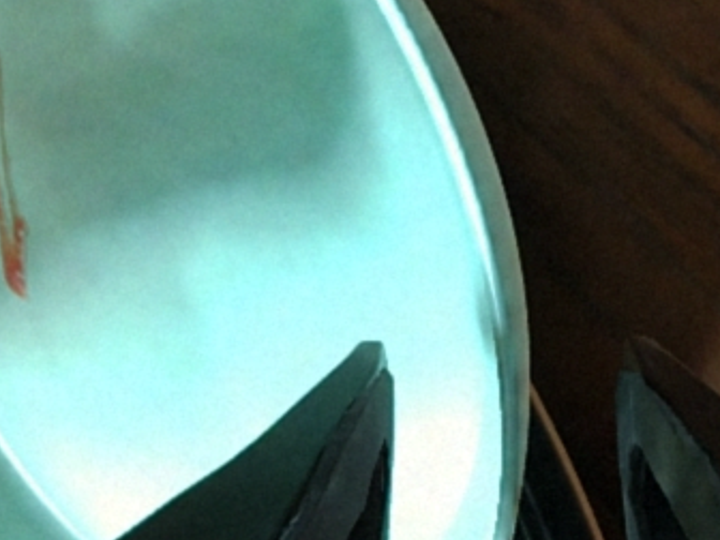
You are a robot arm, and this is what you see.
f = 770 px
Operator: Say which is nearer to the lens: the spot at pixel x=142, y=337 or the spot at pixel x=637, y=193.
Robot: Pretty sure it's the spot at pixel x=637, y=193.
Operator: The spot at pixel x=28, y=498 — depth?
Robot: 20.7 cm or so.
Operator: Which has the lower depth value, the spot at pixel x=718, y=223 or the spot at pixel x=67, y=421?
Robot: The spot at pixel x=718, y=223 is closer.
Operator: If I drew a straight line from the spot at pixel x=637, y=193 to the spot at pixel x=718, y=223, how long would it be?
Robot: Roughly 1.4 cm.
Operator: does the spot at pixel x=386, y=206 exceed 20 cm in distance from the camera
Robot: No
Operator: Work out how far the spot at pixel x=468, y=5 is from the camera's viewpoint.
Robot: Around 13.6 cm.
